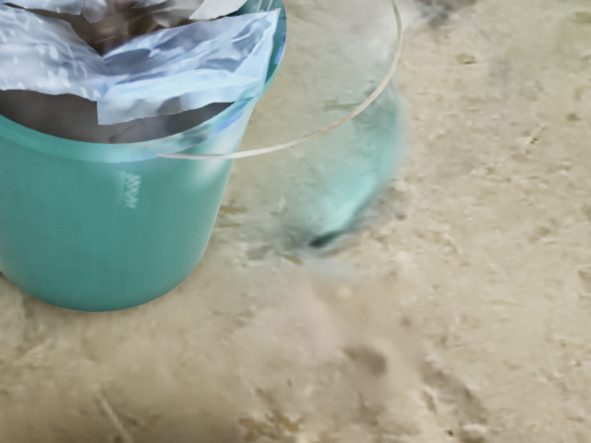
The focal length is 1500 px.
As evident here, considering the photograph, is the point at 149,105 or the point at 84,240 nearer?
the point at 149,105

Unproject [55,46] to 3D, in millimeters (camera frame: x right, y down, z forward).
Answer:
(-171, -125, 1075)

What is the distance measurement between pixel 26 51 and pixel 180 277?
277mm

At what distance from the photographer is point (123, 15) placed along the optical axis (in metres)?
1.162

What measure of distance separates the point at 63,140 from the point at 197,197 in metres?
0.153

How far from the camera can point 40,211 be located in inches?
44.07

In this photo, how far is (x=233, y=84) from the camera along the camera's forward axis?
107.0 centimetres

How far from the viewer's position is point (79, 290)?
3.967 ft

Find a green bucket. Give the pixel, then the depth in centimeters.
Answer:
[150, 194], 110.3 centimeters

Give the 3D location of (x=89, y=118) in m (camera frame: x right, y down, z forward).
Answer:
(-0.151, -0.075, 1.102)

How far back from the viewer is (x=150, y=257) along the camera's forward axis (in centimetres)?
118.6

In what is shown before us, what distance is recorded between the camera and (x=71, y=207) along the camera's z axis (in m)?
1.103

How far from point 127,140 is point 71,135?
0.041m

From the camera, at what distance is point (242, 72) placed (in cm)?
107.7

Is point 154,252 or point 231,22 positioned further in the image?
point 154,252

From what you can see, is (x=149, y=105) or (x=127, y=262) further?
(x=127, y=262)

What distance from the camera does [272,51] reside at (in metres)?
1.110
